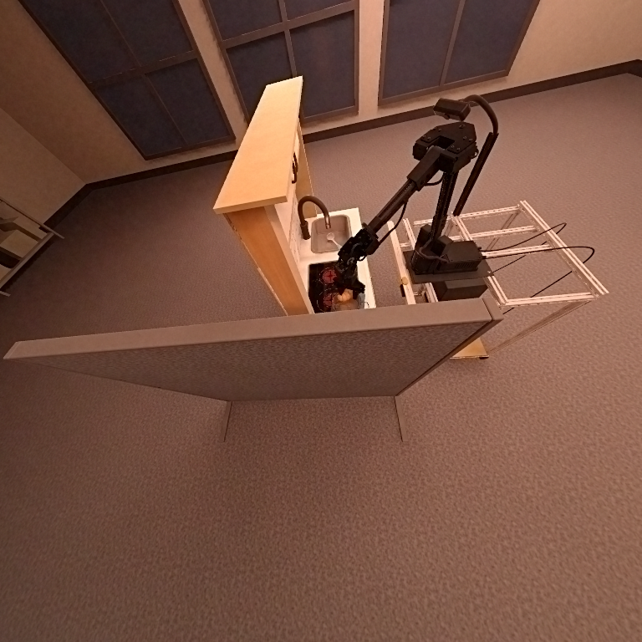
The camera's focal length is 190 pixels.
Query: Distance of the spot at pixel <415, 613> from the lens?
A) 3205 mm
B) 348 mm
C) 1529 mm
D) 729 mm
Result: D)
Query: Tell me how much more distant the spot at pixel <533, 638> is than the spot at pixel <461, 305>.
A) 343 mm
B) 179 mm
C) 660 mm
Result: A)
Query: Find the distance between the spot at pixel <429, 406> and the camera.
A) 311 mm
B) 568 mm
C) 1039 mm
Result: C)
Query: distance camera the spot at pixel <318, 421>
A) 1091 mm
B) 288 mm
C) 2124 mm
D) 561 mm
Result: A)
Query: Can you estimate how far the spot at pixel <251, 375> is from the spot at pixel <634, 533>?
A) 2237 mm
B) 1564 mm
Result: B)
